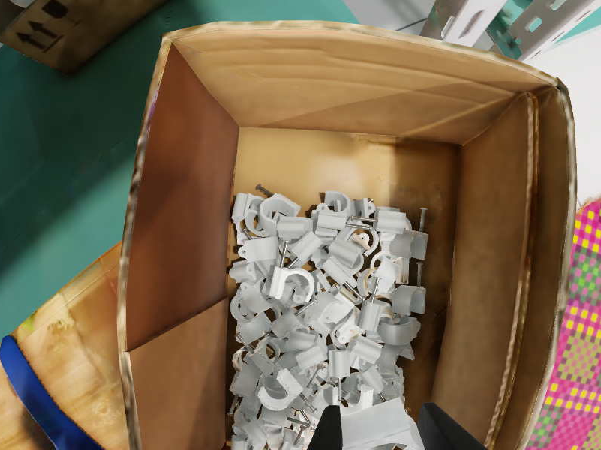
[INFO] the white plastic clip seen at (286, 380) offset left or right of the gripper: Left 35 mm.
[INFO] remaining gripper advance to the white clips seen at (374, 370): 112 mm.
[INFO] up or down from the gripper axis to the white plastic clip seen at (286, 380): Down.
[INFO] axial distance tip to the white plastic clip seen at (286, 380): 97 mm.
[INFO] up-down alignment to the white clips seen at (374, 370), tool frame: Down 76 mm.
